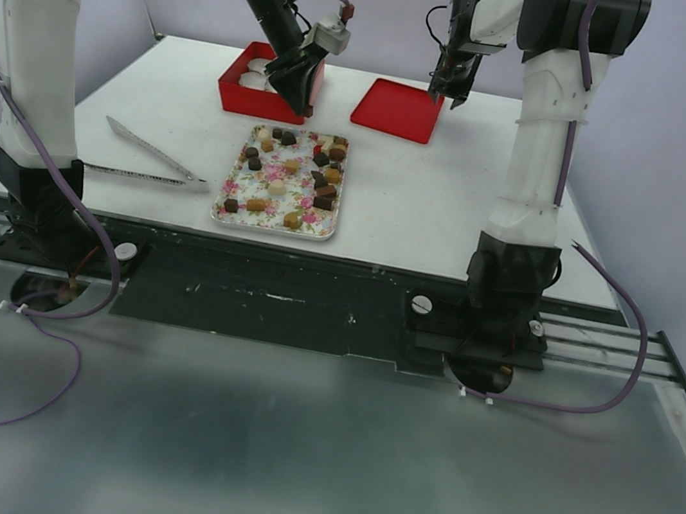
the red box lid at column 411, row 108 farther than the point at column 17, row 5 by (cm): 55.8
nearer item, the point at column 477, row 353 vs the point at column 632, row 378: point at column 632, row 378
the point at column 103, row 345 camera range (cm): 40.9
camera-nearest of the point at column 328, row 333 and the point at column 539, row 33: point at column 539, row 33
depth to the point at column 98, row 447 (cm): 34.6
